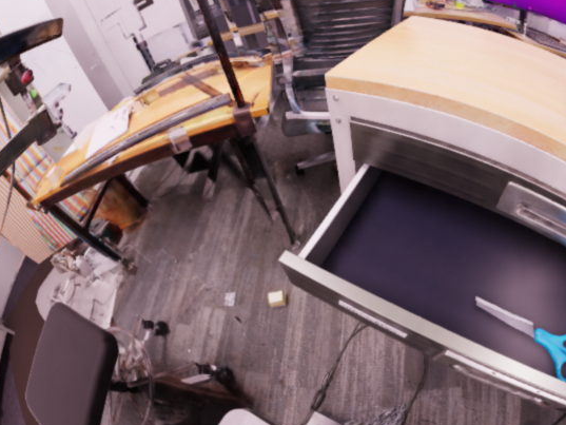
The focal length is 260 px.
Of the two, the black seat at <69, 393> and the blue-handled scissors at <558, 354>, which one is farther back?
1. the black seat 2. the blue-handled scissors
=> 1.
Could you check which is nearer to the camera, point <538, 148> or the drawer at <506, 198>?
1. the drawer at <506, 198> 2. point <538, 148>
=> 2.
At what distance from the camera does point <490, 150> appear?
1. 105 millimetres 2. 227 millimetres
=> 2.
